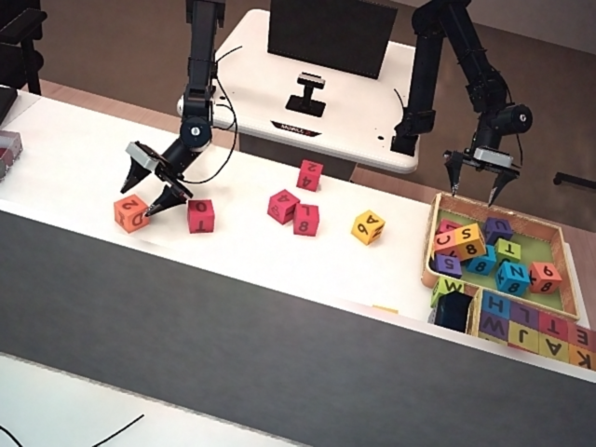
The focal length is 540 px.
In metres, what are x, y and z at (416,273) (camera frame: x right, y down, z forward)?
(0.256, 0.107, 1.159)

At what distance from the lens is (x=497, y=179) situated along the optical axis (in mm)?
1203

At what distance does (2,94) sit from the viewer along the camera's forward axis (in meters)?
1.324

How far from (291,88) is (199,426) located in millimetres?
1111

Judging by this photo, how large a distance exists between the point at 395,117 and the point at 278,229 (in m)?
0.645

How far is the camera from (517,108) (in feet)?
3.679

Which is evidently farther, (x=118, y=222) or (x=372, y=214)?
(x=372, y=214)

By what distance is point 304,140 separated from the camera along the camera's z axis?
1479 millimetres

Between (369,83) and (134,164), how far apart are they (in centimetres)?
93.1

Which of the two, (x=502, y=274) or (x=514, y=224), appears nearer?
(x=502, y=274)

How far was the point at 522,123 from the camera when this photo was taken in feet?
3.710

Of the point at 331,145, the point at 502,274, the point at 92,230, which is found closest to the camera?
the point at 92,230

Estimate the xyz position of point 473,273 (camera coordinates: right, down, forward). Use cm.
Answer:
(38.8, 11.0, 118.8)

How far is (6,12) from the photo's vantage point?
198.7 centimetres

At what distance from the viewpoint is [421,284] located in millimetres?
1137

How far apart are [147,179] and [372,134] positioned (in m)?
0.654

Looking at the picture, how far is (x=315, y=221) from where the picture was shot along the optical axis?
1153 millimetres
